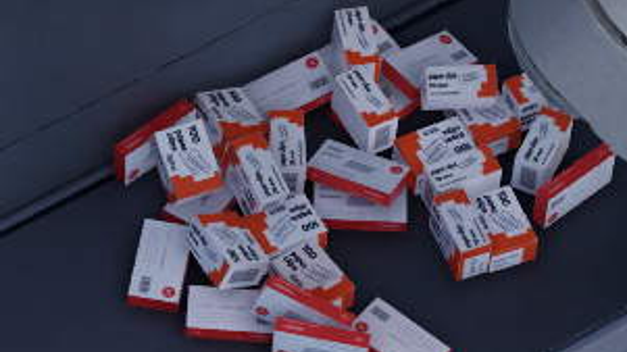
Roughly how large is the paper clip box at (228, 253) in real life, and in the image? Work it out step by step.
Physical size ≈ 6.1 cm
Endpoints: (202, 214), (249, 285)
Size in pixels = √((249 - 202)² + (285 - 214)²) = 85 px
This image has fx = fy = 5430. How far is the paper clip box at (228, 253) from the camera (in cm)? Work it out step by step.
Distance from the camera = focal length · physical size / size in pixels = 5430 · 6.1 / 85 = 389.7 cm
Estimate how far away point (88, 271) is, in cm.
387.9
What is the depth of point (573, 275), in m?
3.925
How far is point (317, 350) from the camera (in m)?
3.838
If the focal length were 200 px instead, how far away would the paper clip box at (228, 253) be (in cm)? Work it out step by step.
Distance from the camera = focal length · physical size / size in pixels = 200 · 6.1 / 85 = 14.4 cm
